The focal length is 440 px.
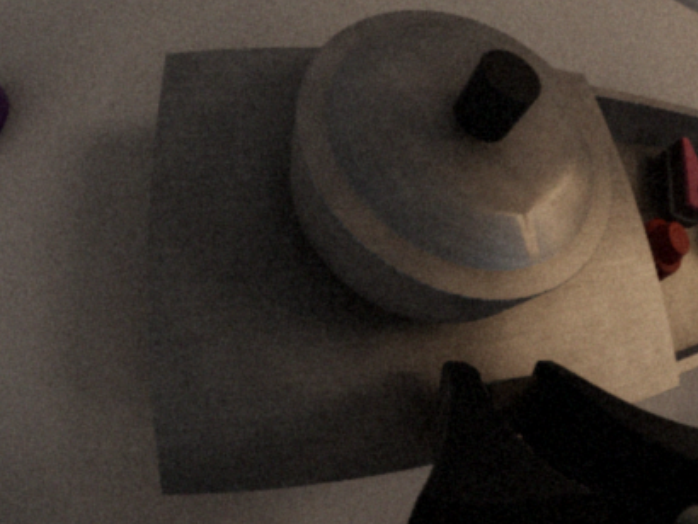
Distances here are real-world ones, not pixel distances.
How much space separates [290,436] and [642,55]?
368 millimetres

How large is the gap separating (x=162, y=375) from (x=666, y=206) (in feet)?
0.836

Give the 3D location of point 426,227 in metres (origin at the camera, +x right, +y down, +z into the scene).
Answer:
(0.017, -0.008, 0.096)

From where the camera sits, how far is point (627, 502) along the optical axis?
61 mm

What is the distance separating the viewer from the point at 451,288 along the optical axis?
9.5 cm

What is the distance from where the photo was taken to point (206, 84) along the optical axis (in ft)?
0.446

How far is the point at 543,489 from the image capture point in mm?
46

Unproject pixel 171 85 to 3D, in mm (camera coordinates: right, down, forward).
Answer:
(-61, -60, 134)

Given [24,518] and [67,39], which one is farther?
[67,39]

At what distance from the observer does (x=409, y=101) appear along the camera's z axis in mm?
103

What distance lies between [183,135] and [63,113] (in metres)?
0.106

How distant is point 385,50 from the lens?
10.9 centimetres

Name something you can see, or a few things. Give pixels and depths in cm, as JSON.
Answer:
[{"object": "cake", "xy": [681, 196], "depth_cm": 19.1}, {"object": "cover", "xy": [457, 230], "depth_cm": 9.6}]

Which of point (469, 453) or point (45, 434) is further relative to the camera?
point (45, 434)

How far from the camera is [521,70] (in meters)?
0.090

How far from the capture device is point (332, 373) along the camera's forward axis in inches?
4.52

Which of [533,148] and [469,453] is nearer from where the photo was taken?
[469,453]

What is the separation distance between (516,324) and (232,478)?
93 mm
